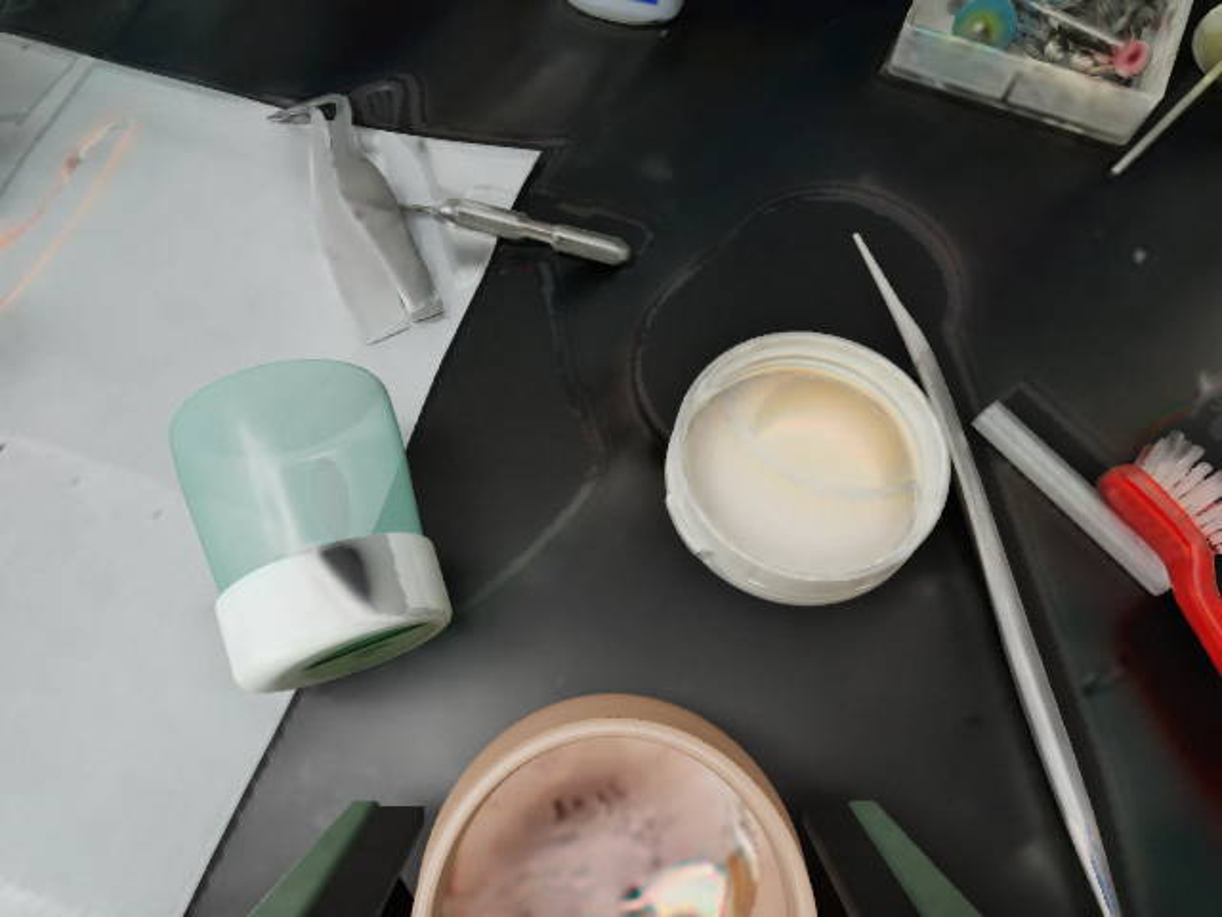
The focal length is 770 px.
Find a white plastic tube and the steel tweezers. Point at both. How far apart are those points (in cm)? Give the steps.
White plastic tube: pixel (1106, 528), depth ≈ 16.3 cm
Steel tweezers: pixel (369, 234), depth ≈ 19.3 cm
Offset in the image plane ≈ 17.9 cm
Depth offset = 19.3 − 16.3 = 3.0 cm
Distance = √(offset in the image plane² + depth offset²) = √(17.9² + 3.0²) = 18.1 cm
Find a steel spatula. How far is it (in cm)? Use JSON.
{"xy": [1033, 694], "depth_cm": 15.1}
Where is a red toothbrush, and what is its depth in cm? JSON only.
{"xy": [1171, 514], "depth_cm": 15.3}
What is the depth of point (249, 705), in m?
0.154
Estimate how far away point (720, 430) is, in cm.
17.7
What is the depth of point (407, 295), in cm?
18.9
